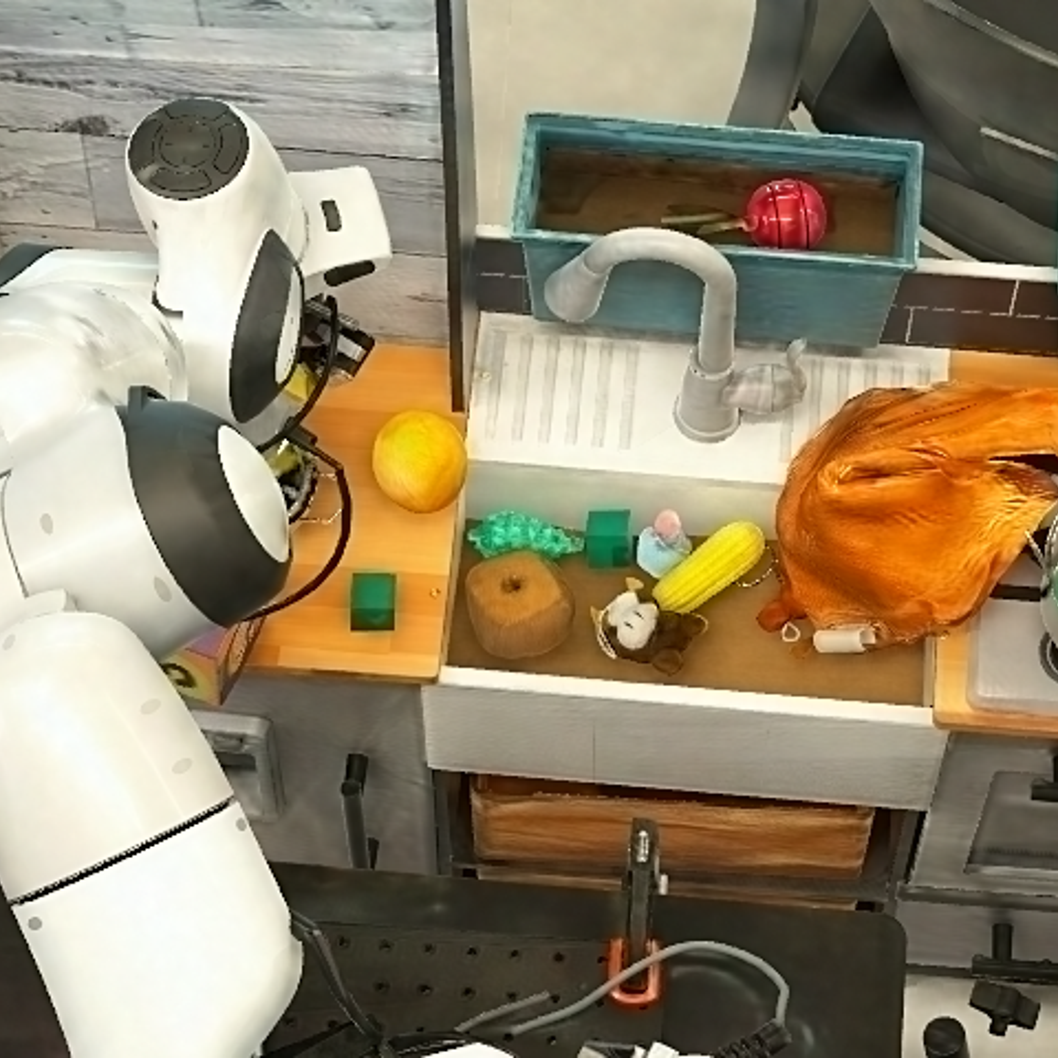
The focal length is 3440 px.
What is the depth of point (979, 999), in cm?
177.6
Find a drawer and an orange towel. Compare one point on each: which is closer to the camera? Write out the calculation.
Drawer: at (962, 942), depth ~ 264.5 cm
Orange towel: at (907, 569), depth ~ 222.7 cm
Depths: 222.7 < 264.5
Closer: orange towel
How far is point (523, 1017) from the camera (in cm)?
199.6
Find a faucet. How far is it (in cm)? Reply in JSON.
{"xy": [594, 265], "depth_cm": 217.8}
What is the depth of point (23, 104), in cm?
214.3
